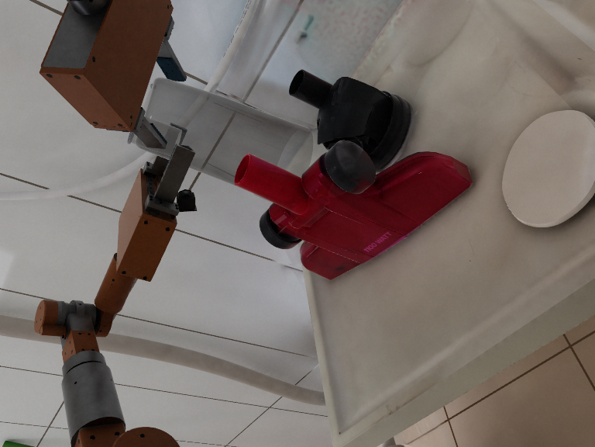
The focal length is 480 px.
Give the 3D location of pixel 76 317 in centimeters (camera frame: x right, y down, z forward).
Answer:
(-30.1, 12.8, 64.8)

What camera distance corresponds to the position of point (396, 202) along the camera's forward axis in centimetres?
48.8

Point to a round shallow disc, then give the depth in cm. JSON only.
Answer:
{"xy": [549, 161], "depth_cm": 39.1}

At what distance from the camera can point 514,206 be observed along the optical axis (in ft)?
1.33

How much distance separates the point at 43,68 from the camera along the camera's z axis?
40.0 cm

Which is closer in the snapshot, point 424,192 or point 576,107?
point 576,107

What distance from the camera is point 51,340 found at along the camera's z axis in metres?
1.03

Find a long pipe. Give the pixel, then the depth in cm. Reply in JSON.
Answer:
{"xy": [192, 357], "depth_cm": 116.4}

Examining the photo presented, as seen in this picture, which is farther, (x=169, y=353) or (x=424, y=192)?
(x=169, y=353)

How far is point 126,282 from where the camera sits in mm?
661

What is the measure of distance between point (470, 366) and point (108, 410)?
1.267 feet

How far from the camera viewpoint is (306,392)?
1400 millimetres

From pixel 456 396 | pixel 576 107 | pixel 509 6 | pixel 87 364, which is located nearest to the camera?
pixel 576 107

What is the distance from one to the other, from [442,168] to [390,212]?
7.1 centimetres

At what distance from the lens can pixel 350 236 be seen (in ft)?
1.74

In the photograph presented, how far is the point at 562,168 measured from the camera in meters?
0.38

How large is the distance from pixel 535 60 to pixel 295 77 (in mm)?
277

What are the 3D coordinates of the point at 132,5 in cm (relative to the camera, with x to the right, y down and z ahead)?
(-15.5, -20.4, 44.7)

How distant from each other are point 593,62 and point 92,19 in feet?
1.50

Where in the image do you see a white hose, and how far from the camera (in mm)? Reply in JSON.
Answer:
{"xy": [11, 194], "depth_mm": 746}
